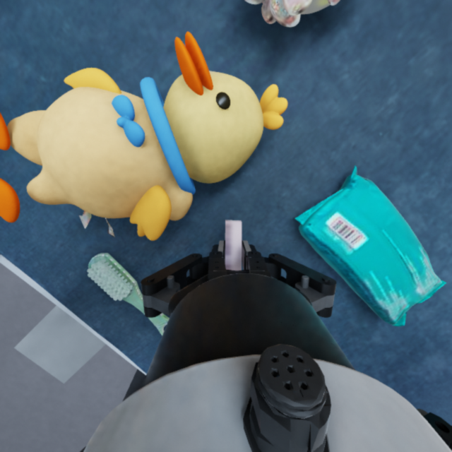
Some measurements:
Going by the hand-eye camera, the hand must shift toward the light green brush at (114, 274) down.
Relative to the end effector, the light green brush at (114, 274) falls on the left.
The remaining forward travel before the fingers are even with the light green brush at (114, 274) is 2.1 centimetres.
